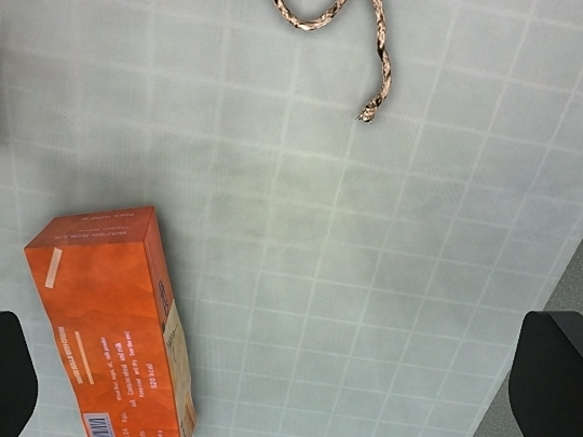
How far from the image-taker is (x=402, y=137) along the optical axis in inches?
13.48

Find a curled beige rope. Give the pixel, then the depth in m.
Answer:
(382, 52), 0.309 m

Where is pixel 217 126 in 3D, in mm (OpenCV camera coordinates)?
(-52, -64, 341)

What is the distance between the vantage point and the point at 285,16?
302 mm

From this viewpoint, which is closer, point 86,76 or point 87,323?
point 86,76

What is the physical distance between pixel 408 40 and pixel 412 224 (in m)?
0.137

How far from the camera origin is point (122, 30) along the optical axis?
12.31 inches

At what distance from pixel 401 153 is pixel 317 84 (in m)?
0.078

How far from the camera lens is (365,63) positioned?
1.047 ft

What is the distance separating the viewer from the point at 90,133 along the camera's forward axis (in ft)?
1.132

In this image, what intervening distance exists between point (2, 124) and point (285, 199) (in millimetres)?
204

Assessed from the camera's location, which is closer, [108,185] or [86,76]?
[86,76]

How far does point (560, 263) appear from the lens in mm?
390

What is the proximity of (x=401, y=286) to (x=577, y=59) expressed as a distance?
0.207 m

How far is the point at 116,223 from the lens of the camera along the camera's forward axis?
35.3cm

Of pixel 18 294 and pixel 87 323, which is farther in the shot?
pixel 18 294

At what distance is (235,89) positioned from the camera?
0.329 meters

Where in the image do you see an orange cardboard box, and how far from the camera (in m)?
(124,346), 0.374 m

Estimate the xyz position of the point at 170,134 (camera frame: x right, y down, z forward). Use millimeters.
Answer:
(-85, -59, 344)
